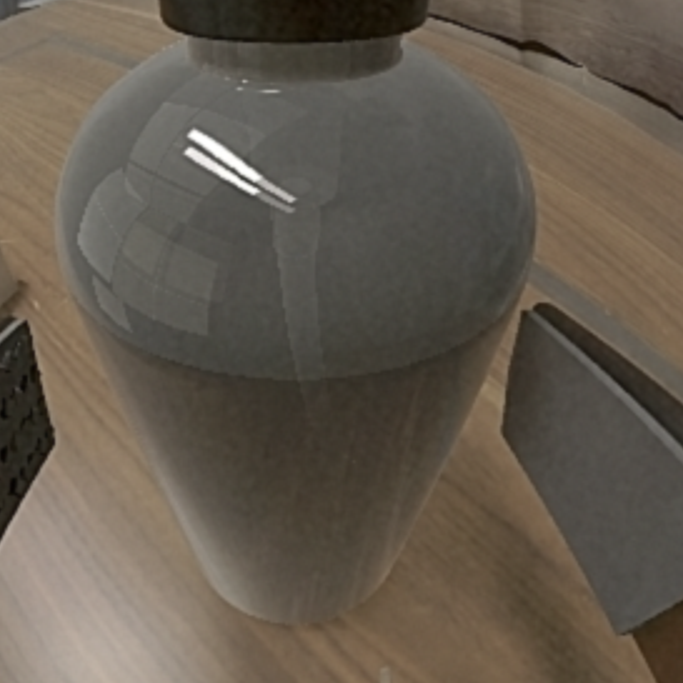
The Euclidean distance from the spot at (481, 676) to the dispenser bottle at pixel (308, 369) measures 0.143 meters.
By my estimate, the dispenser bottle at pixel (308, 369) is 0.056 meters from the camera.
Subtracting the depth of the spot at (534, 349) from that of the spot at (566, 639) gives 0.069 meters.
